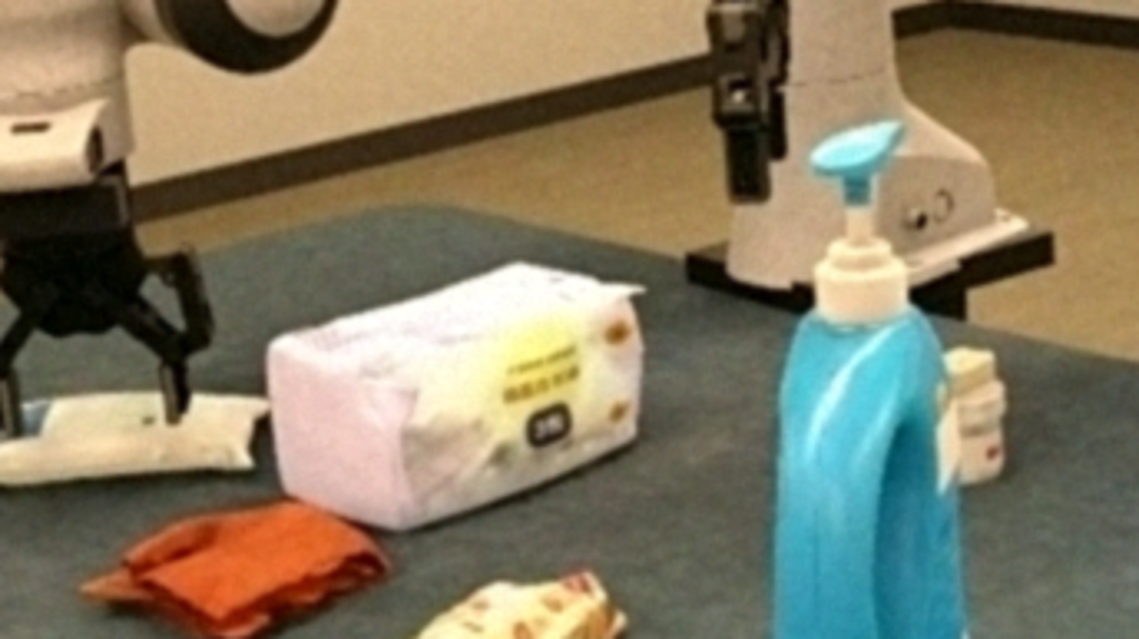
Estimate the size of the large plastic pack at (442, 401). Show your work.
True span ≈ 21.9 cm
Edge pixels: (278, 452), (641, 341)
Span in the image = √((641 − 278)² + (452 − 341)²) = 380 px
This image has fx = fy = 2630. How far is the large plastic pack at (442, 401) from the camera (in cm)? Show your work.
Depth = focal length × true span ÷ span in the image = 2630 × 21.9 ÷ 380 = 151.6 cm
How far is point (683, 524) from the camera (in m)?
1.427
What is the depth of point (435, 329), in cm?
147.3
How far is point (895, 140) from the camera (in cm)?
102.9
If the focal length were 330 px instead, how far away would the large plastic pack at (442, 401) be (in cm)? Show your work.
Depth = focal length × true span ÷ span in the image = 330 × 21.9 ÷ 380 = 19.0 cm
